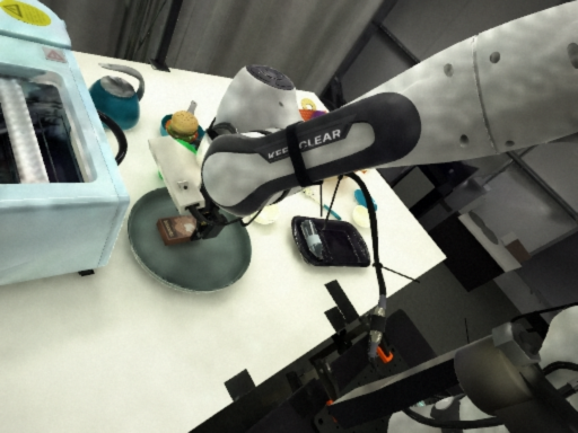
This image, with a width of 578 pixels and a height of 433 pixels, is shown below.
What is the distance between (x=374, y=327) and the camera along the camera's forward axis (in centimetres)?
42.0

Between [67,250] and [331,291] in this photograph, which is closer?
[67,250]

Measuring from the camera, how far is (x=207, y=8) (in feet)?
5.09

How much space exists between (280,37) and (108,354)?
1874mm

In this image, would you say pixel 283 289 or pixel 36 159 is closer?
pixel 36 159

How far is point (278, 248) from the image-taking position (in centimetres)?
83.2

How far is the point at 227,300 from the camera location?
0.67 meters

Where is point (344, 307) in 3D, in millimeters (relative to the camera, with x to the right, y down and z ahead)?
(135, 220, 830)

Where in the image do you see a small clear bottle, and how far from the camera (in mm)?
(307, 229), 890 mm

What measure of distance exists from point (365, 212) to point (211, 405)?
74.9 centimetres

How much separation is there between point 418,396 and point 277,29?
1.99 metres

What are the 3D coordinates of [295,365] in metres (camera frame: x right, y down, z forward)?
(0.028, 0.682, 1.563)

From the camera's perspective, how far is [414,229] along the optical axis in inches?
50.25

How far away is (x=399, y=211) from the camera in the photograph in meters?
1.30

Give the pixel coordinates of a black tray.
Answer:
[341, 249]

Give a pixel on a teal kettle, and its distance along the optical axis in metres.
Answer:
(129, 117), 0.779 metres

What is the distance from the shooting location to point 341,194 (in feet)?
3.76

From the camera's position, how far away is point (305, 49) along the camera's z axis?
82.30 inches

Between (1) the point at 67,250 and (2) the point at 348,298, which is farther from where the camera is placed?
(2) the point at 348,298

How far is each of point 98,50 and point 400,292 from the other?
2.15m
